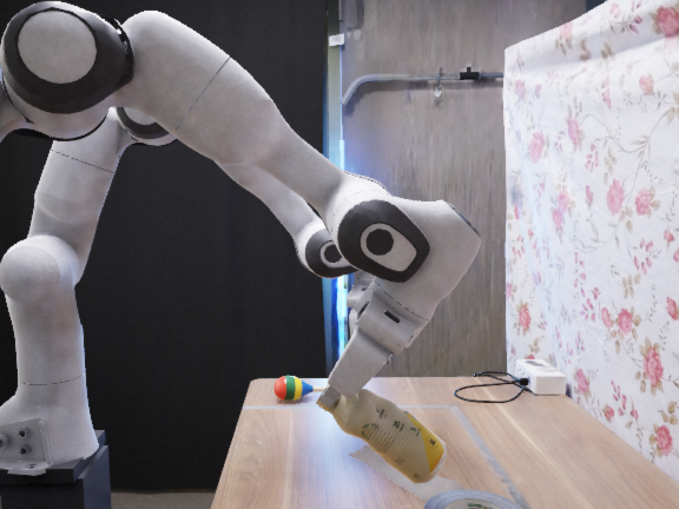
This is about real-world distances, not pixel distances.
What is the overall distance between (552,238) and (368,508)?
83.3 centimetres

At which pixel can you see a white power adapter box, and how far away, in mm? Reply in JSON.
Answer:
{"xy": [541, 383], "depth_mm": 1467}

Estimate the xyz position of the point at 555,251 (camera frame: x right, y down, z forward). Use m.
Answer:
(0.498, -0.007, 1.496)

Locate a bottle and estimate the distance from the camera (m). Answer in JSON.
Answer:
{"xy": [401, 445], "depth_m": 0.811}

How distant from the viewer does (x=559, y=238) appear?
1.47 m

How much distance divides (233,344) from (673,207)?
1990 mm

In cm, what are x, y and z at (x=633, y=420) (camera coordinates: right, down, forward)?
(53.2, 30.1, 118.4)

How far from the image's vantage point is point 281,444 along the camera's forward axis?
1.18m

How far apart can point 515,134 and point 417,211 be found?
3.468ft

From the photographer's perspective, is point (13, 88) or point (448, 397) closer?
point (13, 88)

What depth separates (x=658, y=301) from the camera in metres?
1.10

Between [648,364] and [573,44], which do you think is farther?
[573,44]

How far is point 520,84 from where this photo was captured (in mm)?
1652

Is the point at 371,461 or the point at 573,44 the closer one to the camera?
the point at 371,461

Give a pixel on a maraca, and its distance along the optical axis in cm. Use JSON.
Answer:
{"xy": [284, 385], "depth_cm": 140.5}

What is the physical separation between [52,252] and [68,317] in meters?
0.12

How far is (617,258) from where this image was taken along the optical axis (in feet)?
4.03

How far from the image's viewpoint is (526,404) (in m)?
1.41

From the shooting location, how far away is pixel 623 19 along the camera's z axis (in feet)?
3.86

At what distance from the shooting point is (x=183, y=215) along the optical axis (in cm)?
267.3
